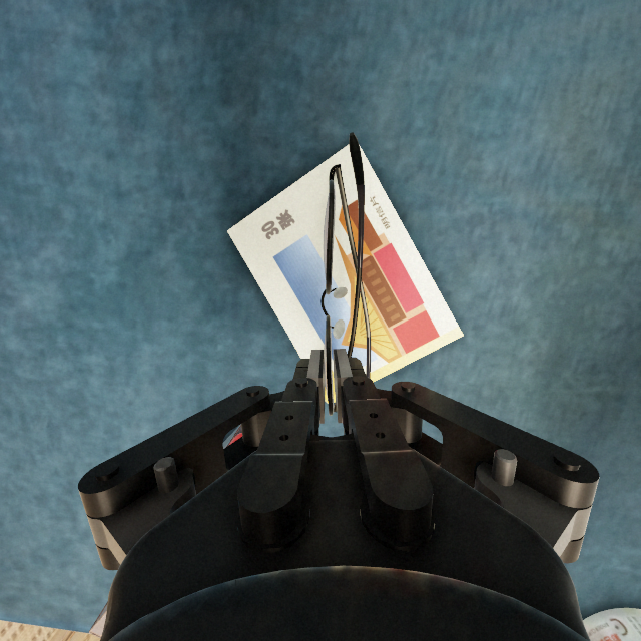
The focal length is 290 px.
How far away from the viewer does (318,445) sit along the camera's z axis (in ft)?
0.27

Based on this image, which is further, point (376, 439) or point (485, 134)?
point (485, 134)

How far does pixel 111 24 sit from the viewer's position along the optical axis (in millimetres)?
175

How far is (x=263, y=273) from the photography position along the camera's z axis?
0.20 metres

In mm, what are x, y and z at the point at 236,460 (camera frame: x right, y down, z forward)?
(-30, 50, 104)

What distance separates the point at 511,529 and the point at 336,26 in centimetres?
24.0

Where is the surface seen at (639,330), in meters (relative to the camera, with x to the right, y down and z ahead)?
(0.220, 0.007, 0.201)

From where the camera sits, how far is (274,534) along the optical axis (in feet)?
0.18

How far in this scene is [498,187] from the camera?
18.5 cm

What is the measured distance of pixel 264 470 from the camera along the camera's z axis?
6.2 cm

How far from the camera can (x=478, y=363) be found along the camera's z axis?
21.4 centimetres

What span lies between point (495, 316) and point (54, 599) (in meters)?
0.51

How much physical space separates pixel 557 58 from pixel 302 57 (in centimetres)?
14.6

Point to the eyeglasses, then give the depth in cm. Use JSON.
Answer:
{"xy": [328, 259], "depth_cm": 12.4}

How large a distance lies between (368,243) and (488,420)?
0.13 meters

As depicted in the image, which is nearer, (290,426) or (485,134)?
(290,426)

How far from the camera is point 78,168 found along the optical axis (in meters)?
0.20

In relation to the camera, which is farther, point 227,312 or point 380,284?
point 227,312
